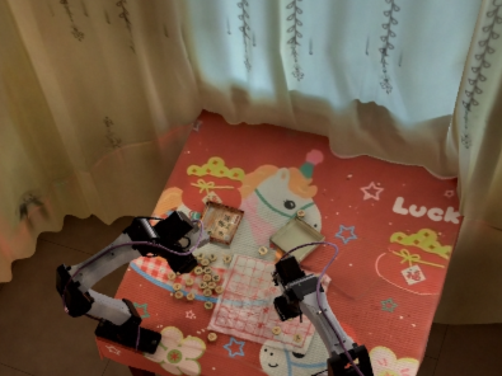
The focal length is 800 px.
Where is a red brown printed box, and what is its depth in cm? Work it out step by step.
Position in the image: (211, 217)
Opposite edges: (199, 216), (237, 228)
Apparent size = √((237 − 199)² + (228 − 216)²) = 40 px
Physical size ≈ 12.9 cm
Distance = focal length × physical size / apparent size = 800 × 12.9 / 40 = 258.0 cm
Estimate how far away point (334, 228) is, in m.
2.48
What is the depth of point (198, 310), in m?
2.43
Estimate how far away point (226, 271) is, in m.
2.47
